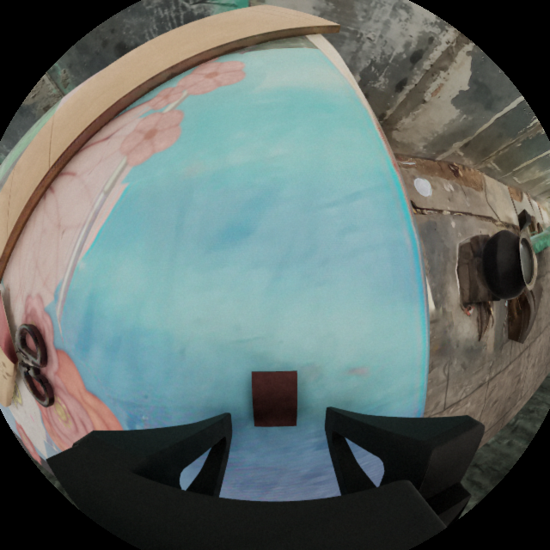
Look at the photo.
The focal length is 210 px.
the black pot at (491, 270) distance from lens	25.2 inches
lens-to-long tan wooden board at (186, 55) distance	4.6 inches
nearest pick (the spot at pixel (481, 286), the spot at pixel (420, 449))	The spot at pixel (420, 449)
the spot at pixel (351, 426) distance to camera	2.3 inches
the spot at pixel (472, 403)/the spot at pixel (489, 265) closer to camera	The spot at pixel (489, 265)
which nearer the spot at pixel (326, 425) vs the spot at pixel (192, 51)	The spot at pixel (326, 425)
